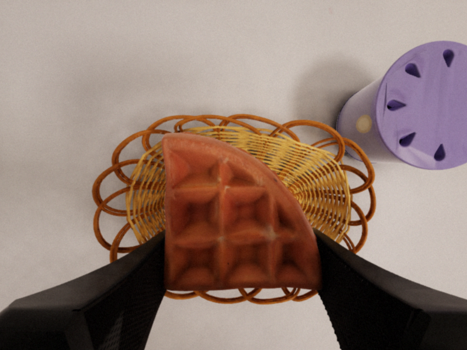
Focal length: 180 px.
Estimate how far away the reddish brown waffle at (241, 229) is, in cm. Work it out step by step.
True size ~ 6.9 cm
Edges: (241, 148), (242, 288)
Apparent size = sqrt((242 - 241)**2 + (288 - 148)**2) = 140 px
Depth = focal length * true size / apparent size = 180 * 6.9 / 140 = 8.9 cm
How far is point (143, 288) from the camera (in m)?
0.072
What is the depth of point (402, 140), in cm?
10.9
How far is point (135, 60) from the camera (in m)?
0.152
